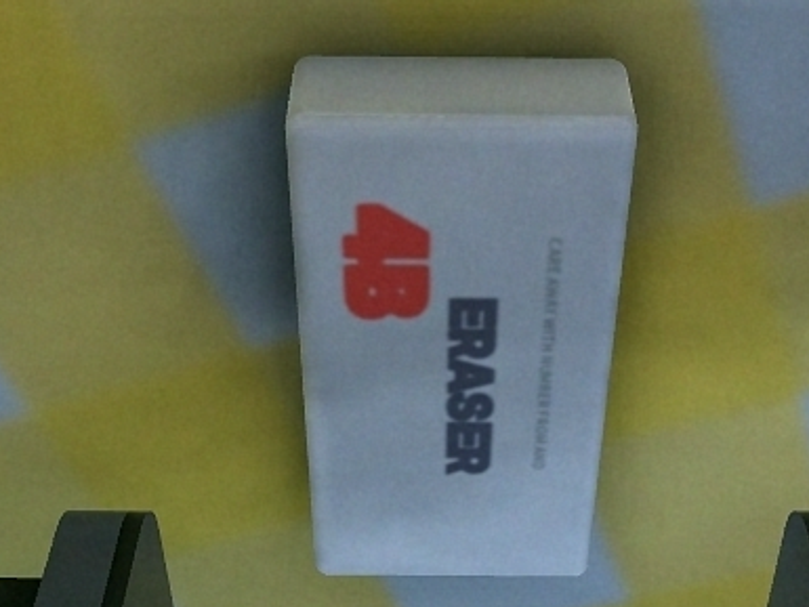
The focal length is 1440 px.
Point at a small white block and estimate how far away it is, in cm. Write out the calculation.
Position in the image: (522, 242)
Endpoints: (298, 316), (615, 316)
Apparent size = 615 - 298 = 317 px
Physical size ~ 3.0 cm
Depth = focal length * physical size / apparent size = 1440 * 3.0 / 317 = 13.6 cm
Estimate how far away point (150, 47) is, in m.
0.133
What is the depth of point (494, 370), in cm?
14.2
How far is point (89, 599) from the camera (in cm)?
10.7
